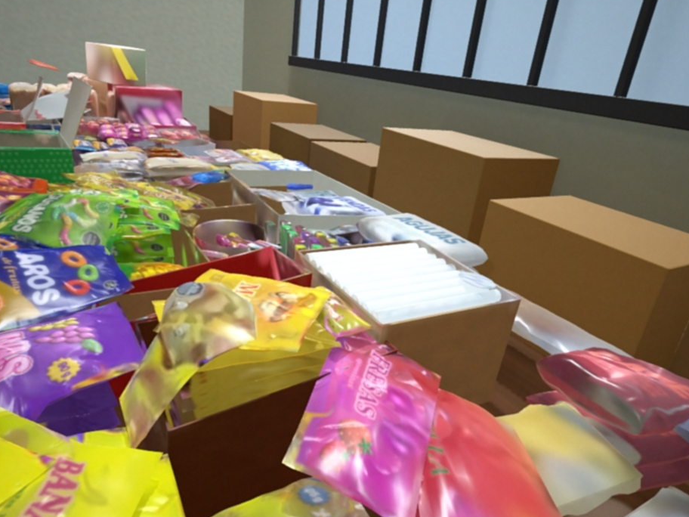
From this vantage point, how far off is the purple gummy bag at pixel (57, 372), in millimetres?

It's 323 millimeters away.

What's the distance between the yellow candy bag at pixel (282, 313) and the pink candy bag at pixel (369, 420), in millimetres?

Just about 116 millimeters.

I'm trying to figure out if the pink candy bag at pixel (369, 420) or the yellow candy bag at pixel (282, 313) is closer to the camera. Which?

I'd say the pink candy bag.

